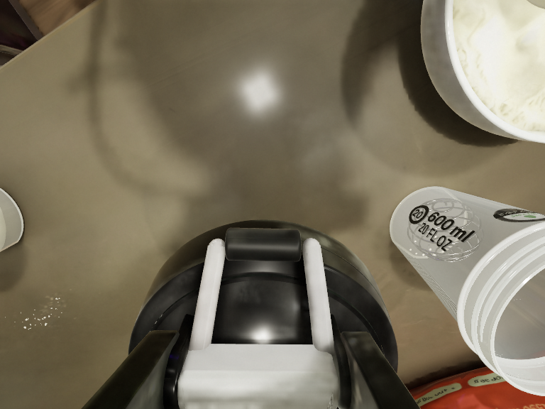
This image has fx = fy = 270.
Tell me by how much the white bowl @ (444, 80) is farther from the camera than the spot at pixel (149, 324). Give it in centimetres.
8.1
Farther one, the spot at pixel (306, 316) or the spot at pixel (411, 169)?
spot at pixel (411, 169)
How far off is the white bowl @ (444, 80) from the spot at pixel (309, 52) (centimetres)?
9.8
